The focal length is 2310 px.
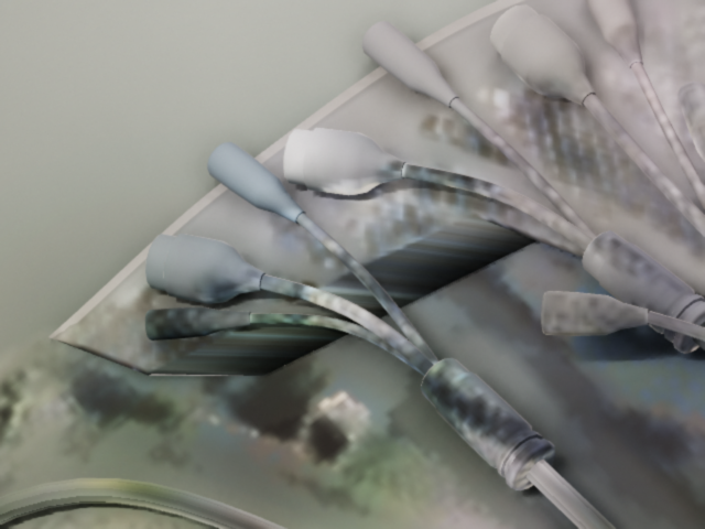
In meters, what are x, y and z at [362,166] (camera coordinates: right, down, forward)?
(0.003, -0.028, 0.660)

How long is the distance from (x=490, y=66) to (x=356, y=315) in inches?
3.68

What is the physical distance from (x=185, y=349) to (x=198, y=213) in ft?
0.151

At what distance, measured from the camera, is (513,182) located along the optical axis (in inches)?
26.09

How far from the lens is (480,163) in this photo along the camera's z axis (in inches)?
26.33

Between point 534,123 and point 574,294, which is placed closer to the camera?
point 574,294

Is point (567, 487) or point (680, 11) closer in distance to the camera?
point (567, 487)

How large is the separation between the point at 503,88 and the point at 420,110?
2.6 cm

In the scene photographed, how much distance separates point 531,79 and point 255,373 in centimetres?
11.7

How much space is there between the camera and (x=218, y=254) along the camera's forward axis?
0.652 meters

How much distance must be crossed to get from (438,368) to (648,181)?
0.084 m

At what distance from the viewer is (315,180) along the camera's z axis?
665mm

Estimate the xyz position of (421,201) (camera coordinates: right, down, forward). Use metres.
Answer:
(0.020, -0.018, 0.667)

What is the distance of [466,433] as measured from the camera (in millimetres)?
615

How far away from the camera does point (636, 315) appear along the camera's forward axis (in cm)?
61.1

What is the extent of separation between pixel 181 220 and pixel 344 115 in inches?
2.28

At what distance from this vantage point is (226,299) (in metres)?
0.656

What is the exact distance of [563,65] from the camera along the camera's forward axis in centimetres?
66.5

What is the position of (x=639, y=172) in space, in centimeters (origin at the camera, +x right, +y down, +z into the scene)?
(8.1, -2.6, 65.3)

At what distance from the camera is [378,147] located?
0.666m
